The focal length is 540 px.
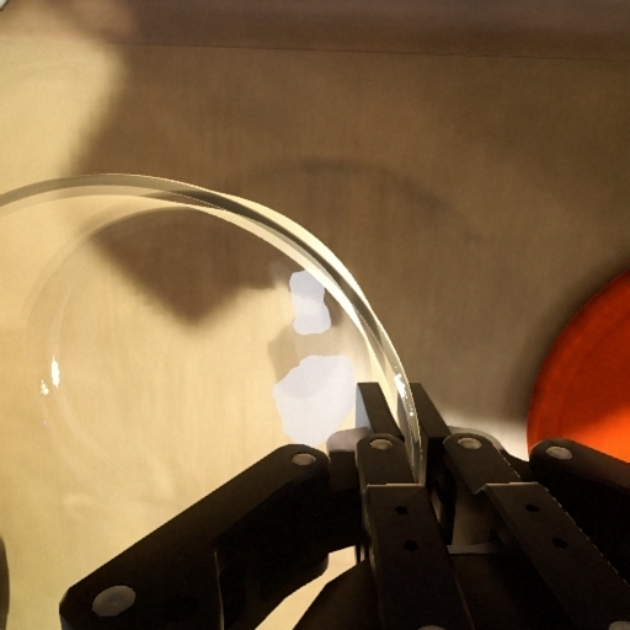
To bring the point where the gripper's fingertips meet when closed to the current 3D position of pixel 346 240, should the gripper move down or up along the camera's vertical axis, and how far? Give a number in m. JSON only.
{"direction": "up", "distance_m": 0.060}

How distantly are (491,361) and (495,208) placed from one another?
6.2 cm

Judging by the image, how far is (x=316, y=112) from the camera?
0.663 feet

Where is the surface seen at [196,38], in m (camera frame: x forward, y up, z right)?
(0.199, 0.102, -0.044)

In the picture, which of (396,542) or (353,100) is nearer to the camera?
(396,542)

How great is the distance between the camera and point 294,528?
0.381ft

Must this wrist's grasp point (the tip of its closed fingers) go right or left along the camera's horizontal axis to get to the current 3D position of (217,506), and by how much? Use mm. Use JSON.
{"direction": "left", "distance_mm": 41}

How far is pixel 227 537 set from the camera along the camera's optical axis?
0.092 meters

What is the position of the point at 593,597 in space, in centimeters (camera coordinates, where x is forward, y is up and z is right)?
(7.4, -3.9, 3.8)

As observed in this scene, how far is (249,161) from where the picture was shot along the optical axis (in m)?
0.208

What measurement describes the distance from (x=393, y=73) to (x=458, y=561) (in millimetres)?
168

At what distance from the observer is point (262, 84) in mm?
201

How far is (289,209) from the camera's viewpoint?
0.212m

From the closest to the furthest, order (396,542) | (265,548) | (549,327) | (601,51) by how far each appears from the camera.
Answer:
(396,542) → (265,548) → (601,51) → (549,327)

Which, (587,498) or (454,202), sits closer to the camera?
(587,498)

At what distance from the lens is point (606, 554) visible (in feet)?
0.381

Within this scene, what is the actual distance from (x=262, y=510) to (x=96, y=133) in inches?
6.73

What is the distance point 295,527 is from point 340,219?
0.128m

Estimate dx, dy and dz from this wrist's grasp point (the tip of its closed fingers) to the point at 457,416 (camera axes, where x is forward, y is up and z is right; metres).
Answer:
(0.061, -0.013, 0.038)

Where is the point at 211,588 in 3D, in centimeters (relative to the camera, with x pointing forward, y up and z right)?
(8.0, -4.1, -1.5)

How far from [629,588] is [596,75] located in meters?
0.179

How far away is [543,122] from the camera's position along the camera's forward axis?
197 millimetres

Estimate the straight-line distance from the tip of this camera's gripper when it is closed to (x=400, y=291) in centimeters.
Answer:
6.4

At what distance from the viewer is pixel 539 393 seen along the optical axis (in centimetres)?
22.0

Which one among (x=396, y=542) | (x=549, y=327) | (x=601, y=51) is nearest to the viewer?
(x=396, y=542)

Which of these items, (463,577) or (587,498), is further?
(587,498)

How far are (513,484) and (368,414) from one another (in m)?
0.048
